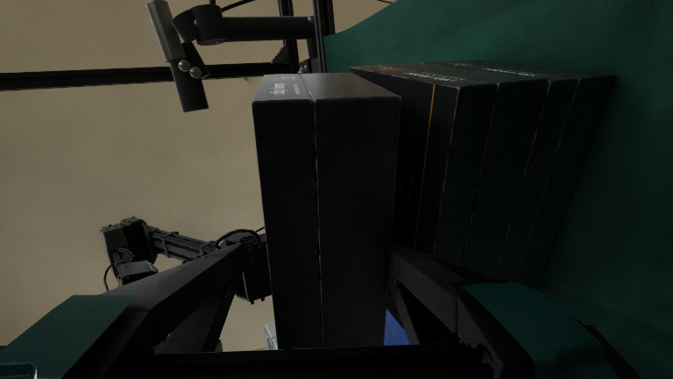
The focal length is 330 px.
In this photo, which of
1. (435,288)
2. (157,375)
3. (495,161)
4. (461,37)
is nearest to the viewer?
(157,375)

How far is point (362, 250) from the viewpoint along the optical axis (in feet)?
0.453

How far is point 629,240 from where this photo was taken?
17.3 centimetres

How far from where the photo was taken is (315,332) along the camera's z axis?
15.4 cm

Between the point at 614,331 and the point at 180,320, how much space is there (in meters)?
0.227

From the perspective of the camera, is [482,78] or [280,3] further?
[280,3]

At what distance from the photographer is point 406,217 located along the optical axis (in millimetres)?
173

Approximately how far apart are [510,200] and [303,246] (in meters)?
0.109

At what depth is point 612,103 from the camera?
169mm

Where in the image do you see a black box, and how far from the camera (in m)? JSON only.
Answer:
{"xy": [343, 292], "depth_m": 0.146}

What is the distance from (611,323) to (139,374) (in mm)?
233

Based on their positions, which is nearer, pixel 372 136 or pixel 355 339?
pixel 372 136

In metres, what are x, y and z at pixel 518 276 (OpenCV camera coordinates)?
(0.112, 0.054, 0.205)

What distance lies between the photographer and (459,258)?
16.8 cm

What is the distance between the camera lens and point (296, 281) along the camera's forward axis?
0.140 m

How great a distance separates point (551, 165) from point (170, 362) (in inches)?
7.26

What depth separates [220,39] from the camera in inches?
16.91

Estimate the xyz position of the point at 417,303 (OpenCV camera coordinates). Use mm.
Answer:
(32, 46, 133)
